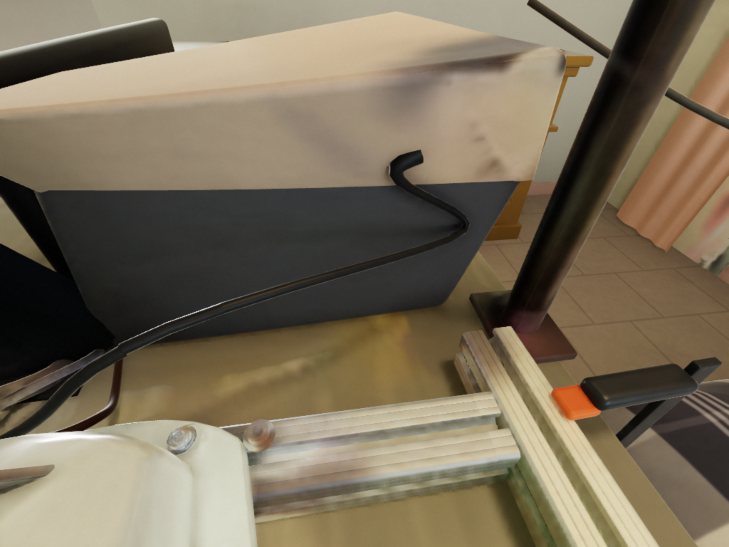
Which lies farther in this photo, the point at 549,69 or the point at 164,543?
the point at 549,69

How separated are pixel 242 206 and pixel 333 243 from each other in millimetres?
64

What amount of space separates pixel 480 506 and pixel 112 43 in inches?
19.61

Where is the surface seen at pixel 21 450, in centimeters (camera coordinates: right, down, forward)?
(-10.7, 5.5, 10.5)

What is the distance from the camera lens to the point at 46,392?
0.235 meters

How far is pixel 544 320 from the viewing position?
0.286 m

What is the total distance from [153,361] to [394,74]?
0.259m

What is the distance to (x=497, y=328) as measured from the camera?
0.779 ft

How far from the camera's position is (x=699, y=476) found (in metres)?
0.286

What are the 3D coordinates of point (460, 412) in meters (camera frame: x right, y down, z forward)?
(0.054, 0.078, 0.190)

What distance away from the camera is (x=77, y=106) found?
141 mm

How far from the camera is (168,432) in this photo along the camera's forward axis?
0.171 metres

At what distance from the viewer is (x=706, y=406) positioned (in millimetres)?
343

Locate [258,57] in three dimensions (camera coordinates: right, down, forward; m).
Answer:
(-0.066, -0.134, 0.208)

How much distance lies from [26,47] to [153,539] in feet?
1.076

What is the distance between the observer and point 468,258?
269mm

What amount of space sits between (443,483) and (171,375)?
0.660 ft

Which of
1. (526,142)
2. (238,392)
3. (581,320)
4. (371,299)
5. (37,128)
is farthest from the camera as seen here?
(581,320)

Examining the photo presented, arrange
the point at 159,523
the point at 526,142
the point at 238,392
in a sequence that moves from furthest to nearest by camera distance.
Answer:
the point at 238,392
the point at 526,142
the point at 159,523

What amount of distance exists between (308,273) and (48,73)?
23.6 centimetres

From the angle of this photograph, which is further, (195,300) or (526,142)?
(195,300)

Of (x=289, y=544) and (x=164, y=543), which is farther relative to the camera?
(x=289, y=544)

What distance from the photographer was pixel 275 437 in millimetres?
178
